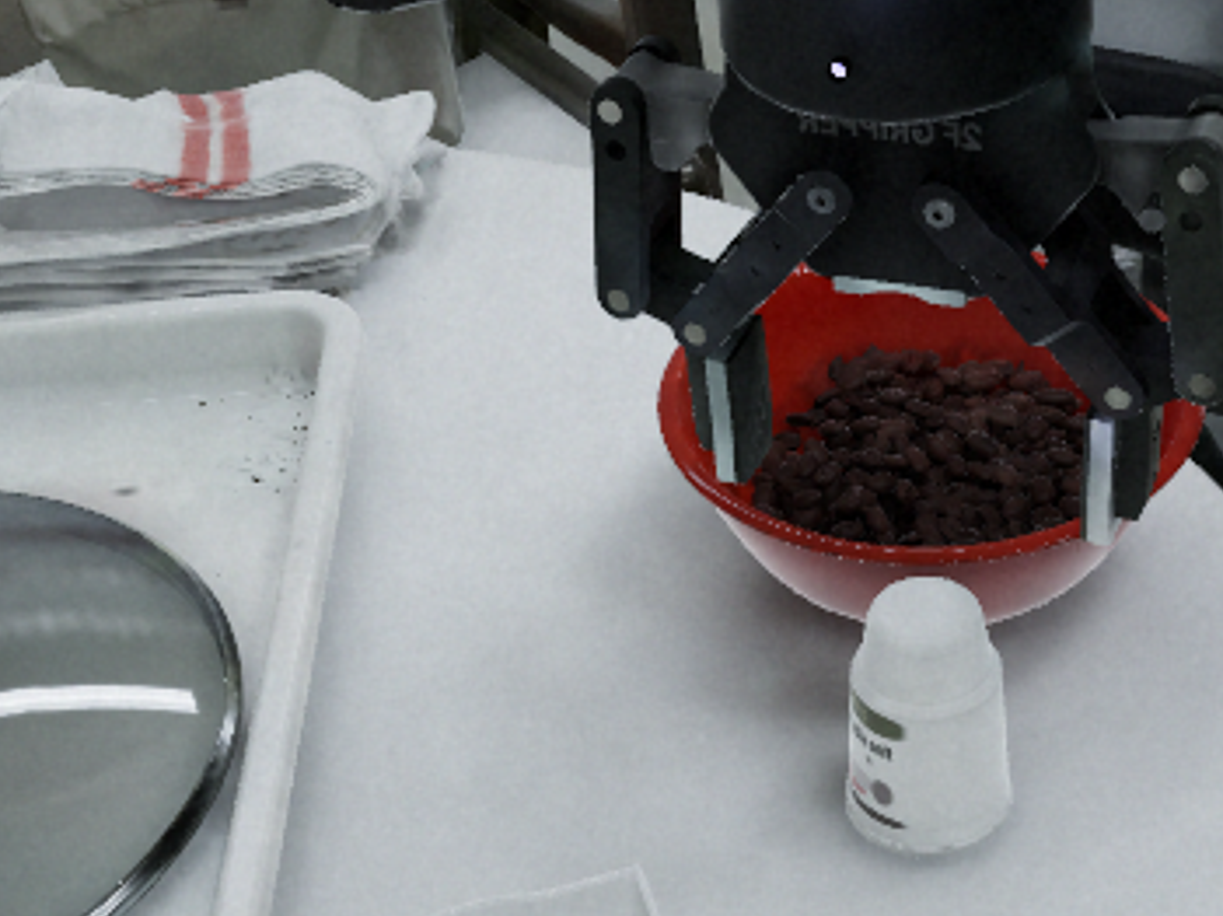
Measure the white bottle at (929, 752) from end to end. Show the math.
Real span ≈ 7.7 cm
Edge pixels: (929, 576), (929, 855)
Span in pixels = 855 - 576 = 279 px
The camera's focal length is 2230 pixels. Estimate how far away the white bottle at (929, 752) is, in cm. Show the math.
Distance from the camera = focal length × real span / span in pixels = 2230 × 7.7 / 279 = 61.5 cm
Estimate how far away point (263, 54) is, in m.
1.173
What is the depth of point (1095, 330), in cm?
47.1
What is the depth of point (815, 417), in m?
0.727
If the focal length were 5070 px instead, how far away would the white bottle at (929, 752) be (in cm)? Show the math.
Distance from the camera = focal length × real span / span in pixels = 5070 × 7.7 / 279 = 139.9 cm
